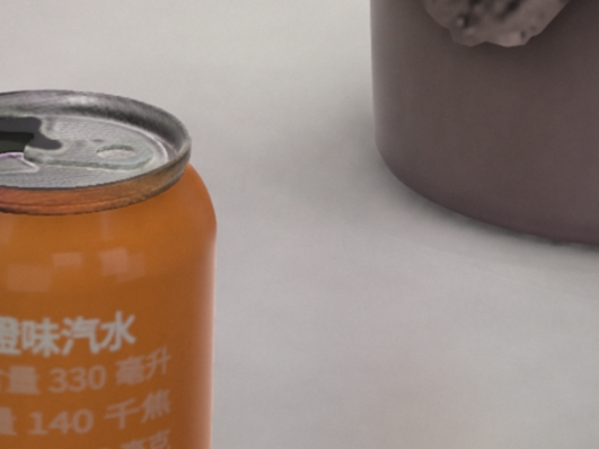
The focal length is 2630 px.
| the surface at <204, 234> z-depth (centimeters) | 51.2 |
| the surface at <69, 222> z-depth (centimeters) | 49.3 |
| the surface at <463, 170> distance from lens (centimeters) | 77.5 |
